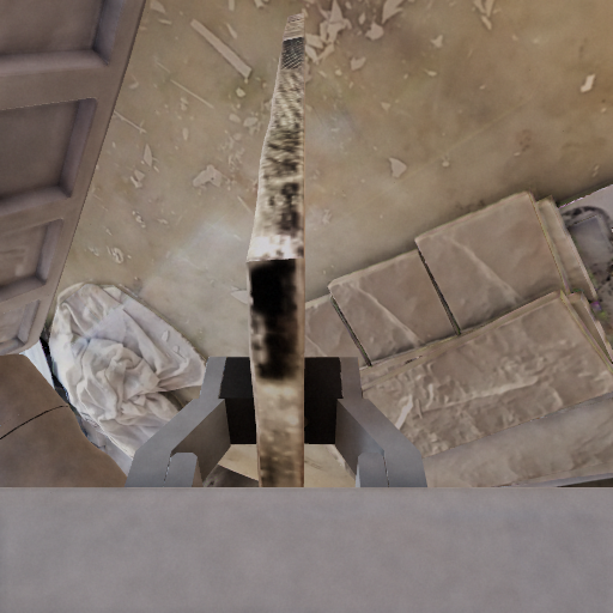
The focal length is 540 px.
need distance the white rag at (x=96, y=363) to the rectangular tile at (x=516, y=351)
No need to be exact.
52 cm
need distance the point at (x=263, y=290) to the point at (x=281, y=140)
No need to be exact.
6 cm
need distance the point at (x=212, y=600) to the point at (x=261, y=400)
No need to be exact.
4 cm
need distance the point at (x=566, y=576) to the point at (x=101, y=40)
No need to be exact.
39 cm
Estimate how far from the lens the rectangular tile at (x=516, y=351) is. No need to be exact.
47 cm
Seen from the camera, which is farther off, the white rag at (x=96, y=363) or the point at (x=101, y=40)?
the white rag at (x=96, y=363)
